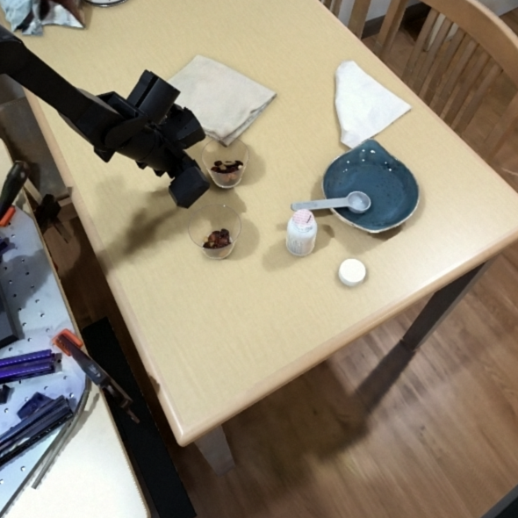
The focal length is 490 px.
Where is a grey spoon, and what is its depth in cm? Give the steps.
Pixel: (363, 205)
Endpoints: (296, 202), (370, 202)
Apparent span = 370 - 296 = 74 px
Physical span: about 14.1 cm
Distance from the camera = focal length * physical span / apparent span = 490 * 14.1 / 74 = 93.4 cm
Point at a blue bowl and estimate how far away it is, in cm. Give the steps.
Pixel: (394, 202)
Endpoints: (337, 157), (402, 222)
Apparent span = sqrt((402 - 337)^2 + (222 - 157)^2) = 92 px
Physical span: about 18.1 cm
Distance from the camera = focal length * physical span / apparent span = 490 * 18.1 / 92 = 96.4 cm
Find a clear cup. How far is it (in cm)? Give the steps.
Pixel: (210, 154)
Endpoints: (214, 181), (232, 137)
Apparent span = sqrt((232 - 214)^2 + (181 - 137)^2) = 48 px
Physical span: about 9.1 cm
Distance from the camera = focal length * physical span / apparent span = 490 * 9.1 / 48 = 92.9 cm
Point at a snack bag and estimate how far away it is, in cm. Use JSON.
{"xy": [54, 5], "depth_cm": 124.4}
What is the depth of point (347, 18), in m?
2.272
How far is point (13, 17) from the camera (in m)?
1.182
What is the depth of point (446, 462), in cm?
138.4
